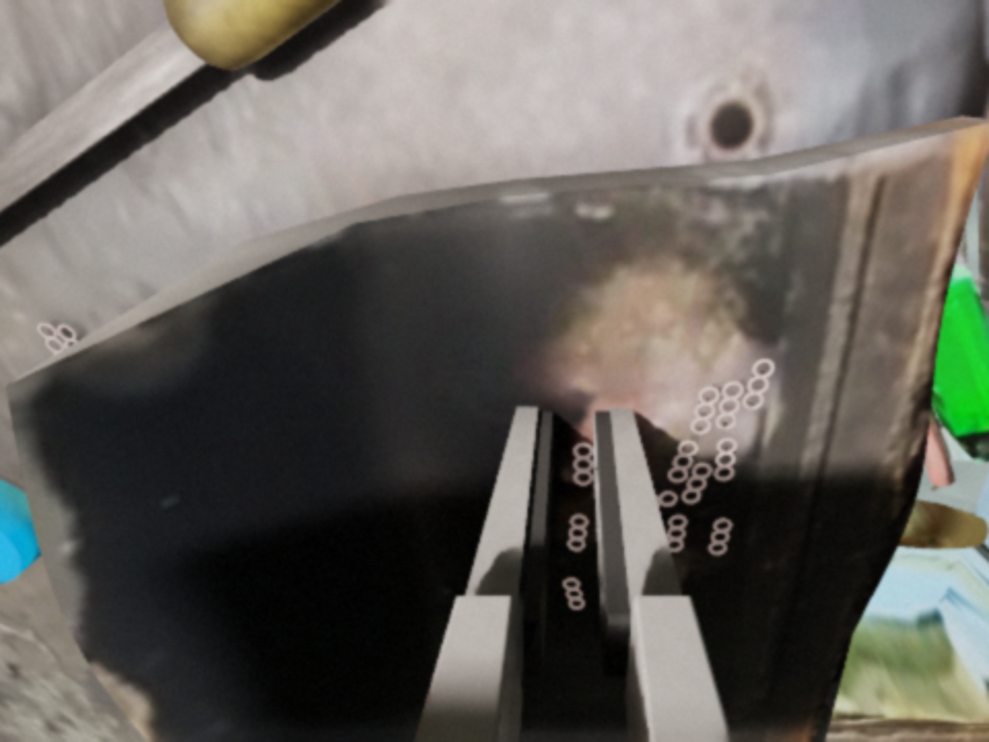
how far do I still have to push forward to be even with the yellow tool handle located at (x=221, y=34)
Measure in cm. Reply in plain English.
Approximately 0.6cm.

how far do I still have to push forward to be even with the spot at (x=965, y=693)
Measure in cm. Reply in plain English.
Approximately 4.2cm.

Estimate the sideways and vertical offset of the yellow tool handle located at (x=221, y=34) from the gripper's line of sight. Measure in cm. Reply in plain English.
5.1cm to the left and 6.7cm up to line up with the yellow tool handle located at (x=221, y=34).

Does reaching the spot at (x=965, y=693) mean moving the hand left or right? Reply in plain English.
Easy: right.

wrist view, fingers at the spot at (x=965, y=693), up or down? Reply in plain English.
Move the hand down.

